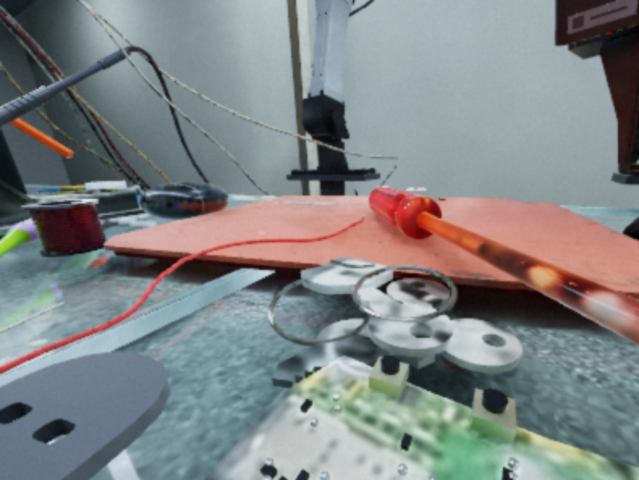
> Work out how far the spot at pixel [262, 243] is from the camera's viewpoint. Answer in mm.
roughly 149mm
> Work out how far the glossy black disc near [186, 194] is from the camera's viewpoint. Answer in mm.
roughly 236mm
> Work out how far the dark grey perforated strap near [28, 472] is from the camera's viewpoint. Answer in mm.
roughly 31mm
